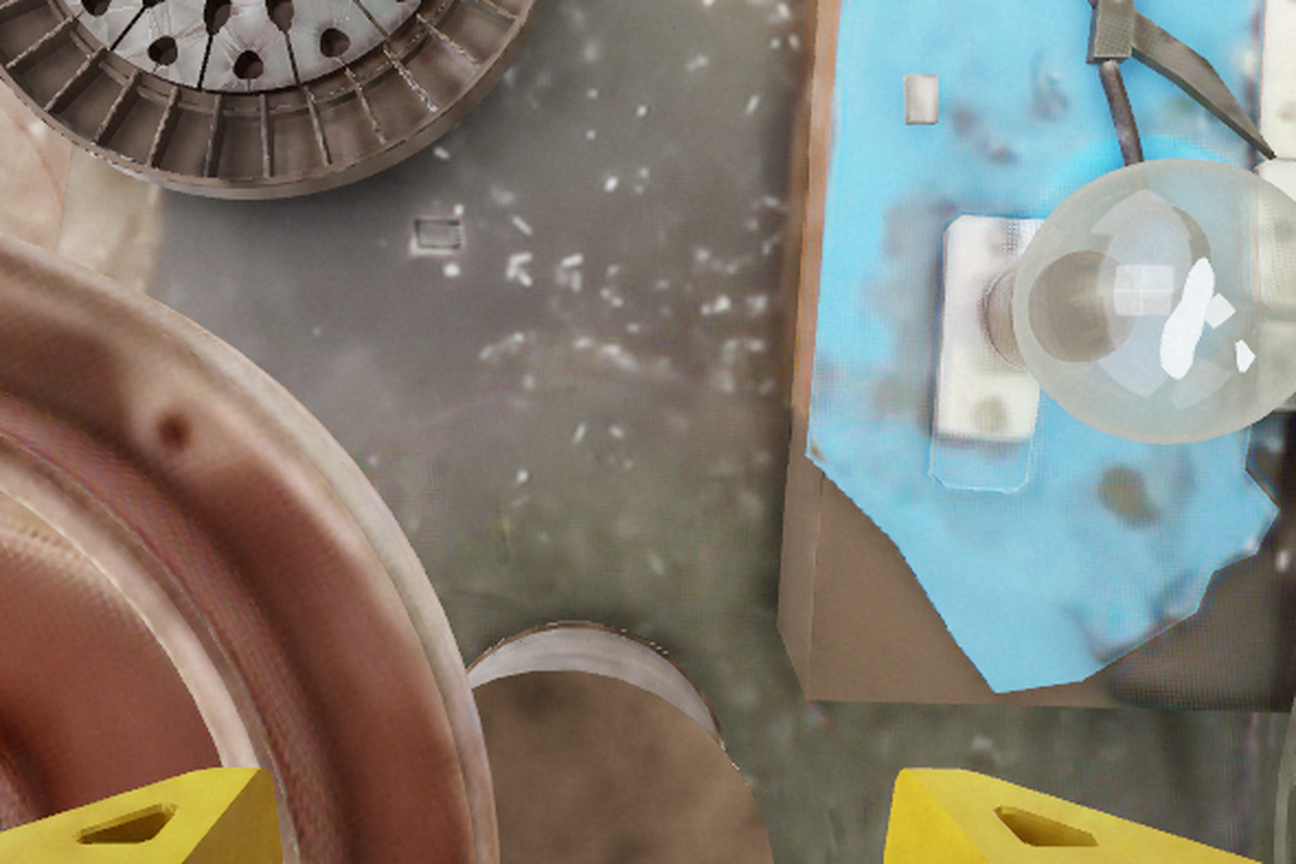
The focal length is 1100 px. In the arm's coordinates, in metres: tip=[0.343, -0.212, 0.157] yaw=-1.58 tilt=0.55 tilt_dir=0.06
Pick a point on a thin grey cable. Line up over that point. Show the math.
Thin grey cable: pixel (1286, 840)
Where the gripper would land: (607, 587)
Error right in the picture ≈ 0.169 m
Error up in the picture ≈ -0.057 m
Picture right, in the arm's axes = (cos(yaw), sin(yaw)) = (cos(-1.58), sin(-1.58)) = (-0.009, -1.000)
Picture up, in the arm's axes = (-sin(yaw), cos(yaw)) = (1.000, -0.009)
Move = error right * picture right + error up * picture up = 0.169 * (-0.009, -1.000) + (-0.057) * (1.000, -0.009) = (-0.059, -0.168) m
Target = tip + move = (0.343, -0.212) + (-0.059, -0.168) = (0.284, -0.380) m
Distance to move = sqrt((-0.059)^2 + (-0.168)^2) = 0.178 m
Lined up already (within 0.02 m)? 0.178 >= 0.02, so no
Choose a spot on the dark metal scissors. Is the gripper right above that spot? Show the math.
Dark metal scissors: pixel (1189, 71)
Where the gripper would land: (607, 587)
Error right in the picture ≈ 0.154 m
Error up in the picture ≈ 0.139 m
Picture right, in the arm's axes = (cos(yaw), sin(yaw)) = (cos(-1.58), sin(-1.58)) = (-0.009, -1.000)
Picture up, in the arm's axes = (-sin(yaw), cos(yaw)) = (1.000, -0.009)
Move = error right * picture right + error up * picture up = 0.154 * (-0.009, -1.000) + 0.139 * (1.000, -0.009) = (0.138, -0.155) m
Target = tip + move = (0.343, -0.212) + (0.138, -0.155) = (0.481, -0.367) m
Distance to move = sqrt(0.138^2 + (-0.155)^2) = 0.208 m
Lined up (within 0.02 m)? 0.208 >= 0.02, so no
